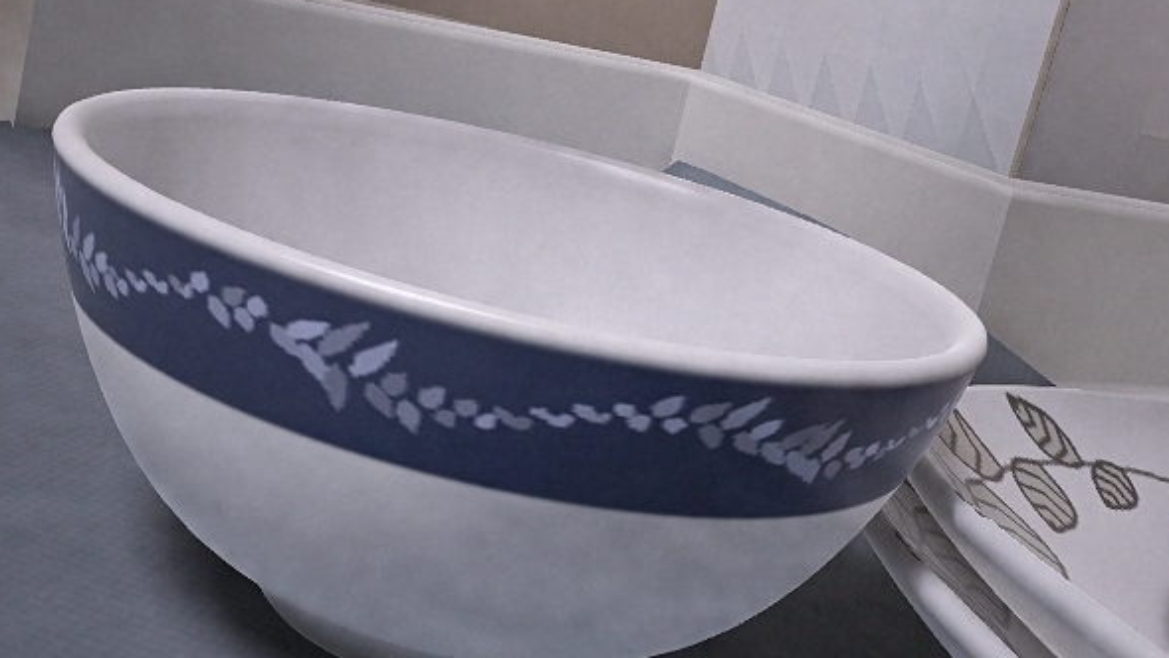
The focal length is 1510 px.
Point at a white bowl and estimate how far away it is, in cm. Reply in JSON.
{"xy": [450, 349], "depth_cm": 14.1}
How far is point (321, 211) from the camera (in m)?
0.240
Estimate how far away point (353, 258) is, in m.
0.243
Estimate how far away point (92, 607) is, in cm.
18.5
